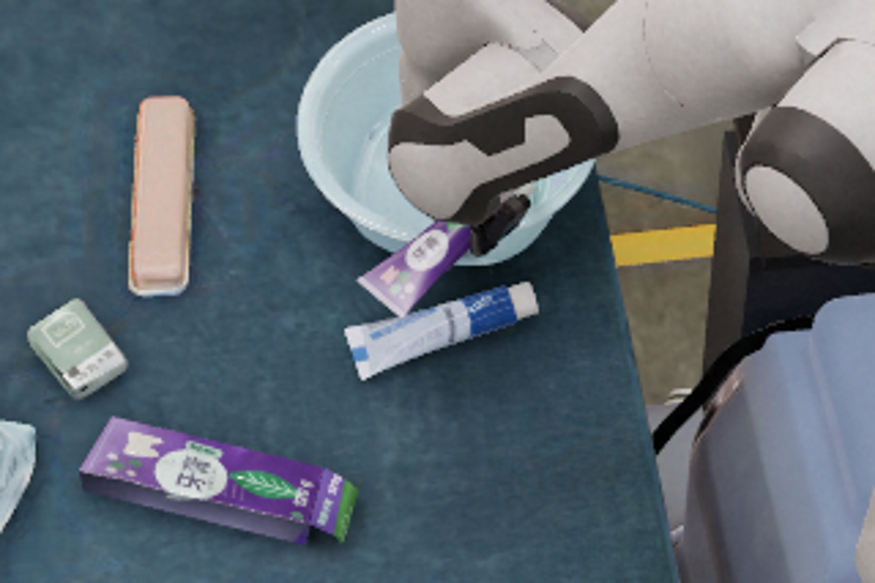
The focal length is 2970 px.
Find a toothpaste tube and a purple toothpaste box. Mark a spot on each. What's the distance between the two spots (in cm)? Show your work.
Toothpaste tube: pixel (392, 286), depth ≈ 238.4 cm
Purple toothpaste box: pixel (143, 474), depth ≈ 239.3 cm
Gap across the image ≈ 25.2 cm
Depth gap = 239.3 − 238.4 = 0.9 cm
Total distance = √(gap across the image² + depth gap²) = √(25.2² + 0.9²) = 25.2 cm
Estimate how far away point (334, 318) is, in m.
2.53
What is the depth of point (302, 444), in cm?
245.8
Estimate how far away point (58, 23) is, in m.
2.69
